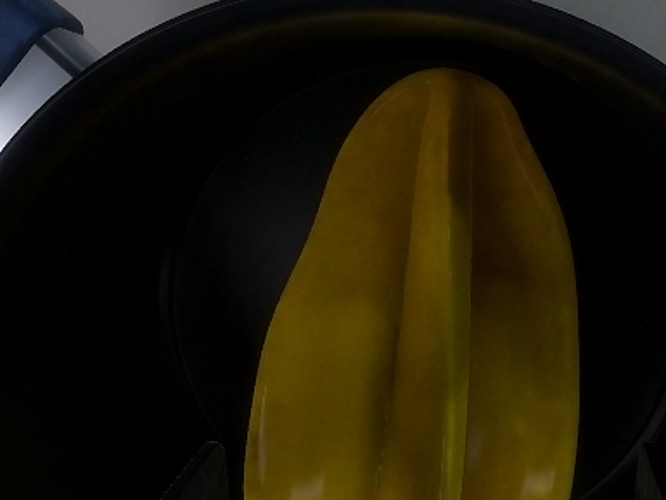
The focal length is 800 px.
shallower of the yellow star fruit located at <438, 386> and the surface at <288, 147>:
The yellow star fruit located at <438, 386>.
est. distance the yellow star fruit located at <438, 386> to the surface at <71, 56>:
9 cm.
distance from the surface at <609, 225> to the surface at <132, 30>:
14 cm.
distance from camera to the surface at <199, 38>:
14 cm.
